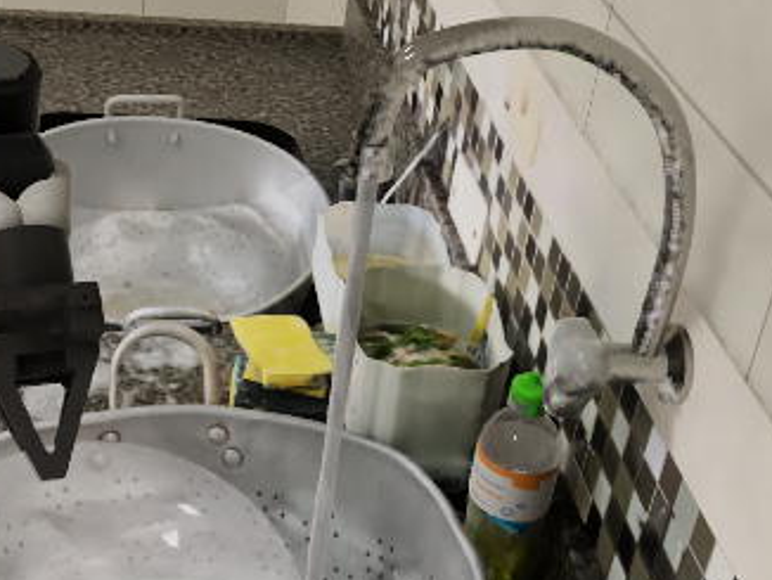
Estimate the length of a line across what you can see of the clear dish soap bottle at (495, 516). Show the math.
Physical size ≈ 5.4 cm
Opposite edges: (466, 510), (539, 527)
Apparent size = √((539 − 466)² + (527 − 510)²) = 75 px
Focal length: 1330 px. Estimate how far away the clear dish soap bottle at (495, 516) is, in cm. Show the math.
Depth = focal length × physical size ÷ apparent size = 1330 × 5.4 ÷ 75 = 95.8 cm
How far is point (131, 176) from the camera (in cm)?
174.1
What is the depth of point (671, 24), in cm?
89.6
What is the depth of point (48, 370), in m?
0.772
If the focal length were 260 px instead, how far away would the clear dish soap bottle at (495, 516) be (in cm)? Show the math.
Depth = focal length × physical size ÷ apparent size = 260 × 5.4 ÷ 75 = 18.7 cm
